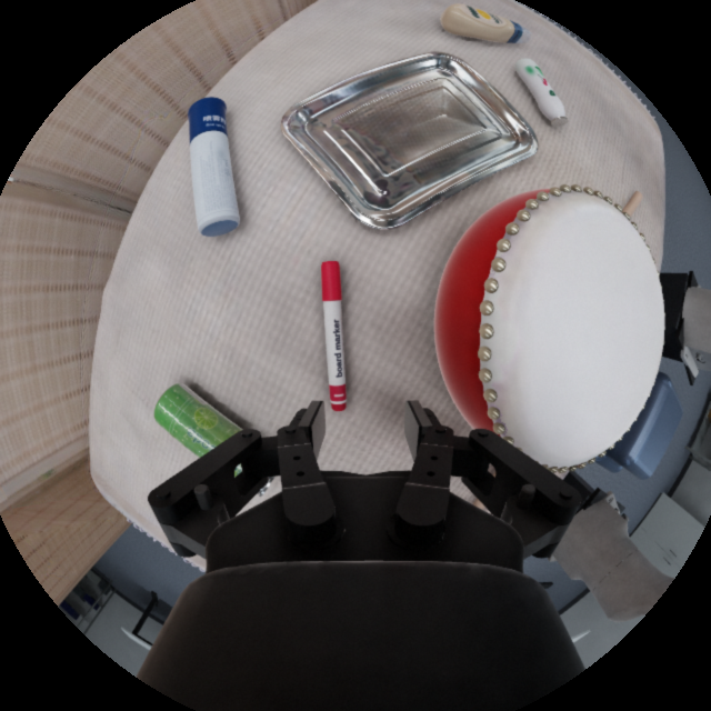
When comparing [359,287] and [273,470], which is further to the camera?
[359,287]

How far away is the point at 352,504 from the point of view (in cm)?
6.8

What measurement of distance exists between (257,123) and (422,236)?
0.764ft

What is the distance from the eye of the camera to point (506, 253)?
12.8cm

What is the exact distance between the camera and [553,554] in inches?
12.59

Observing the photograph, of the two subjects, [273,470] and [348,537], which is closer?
[348,537]

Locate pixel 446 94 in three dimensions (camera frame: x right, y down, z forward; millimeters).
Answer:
(107, -309, 198)

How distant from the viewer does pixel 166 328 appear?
262 mm

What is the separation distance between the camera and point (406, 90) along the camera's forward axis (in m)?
0.199

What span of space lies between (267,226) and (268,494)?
0.317 metres

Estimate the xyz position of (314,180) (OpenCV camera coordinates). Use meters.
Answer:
(-0.041, -0.176, 0.229)

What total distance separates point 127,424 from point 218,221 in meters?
0.326

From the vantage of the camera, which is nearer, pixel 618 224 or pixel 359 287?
pixel 618 224

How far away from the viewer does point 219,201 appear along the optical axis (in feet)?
0.648

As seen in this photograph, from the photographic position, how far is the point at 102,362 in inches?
10.81

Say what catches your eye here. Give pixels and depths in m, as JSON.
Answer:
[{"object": "white spray can", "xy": [217, 176], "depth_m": 0.192}, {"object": "silver metal tray", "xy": [416, 129], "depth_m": 0.212}, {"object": "red drum", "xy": [586, 363], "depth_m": 0.128}, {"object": "green can", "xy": [202, 430], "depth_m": 0.231}]

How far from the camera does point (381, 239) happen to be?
241mm

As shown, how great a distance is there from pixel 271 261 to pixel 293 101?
0.674 feet
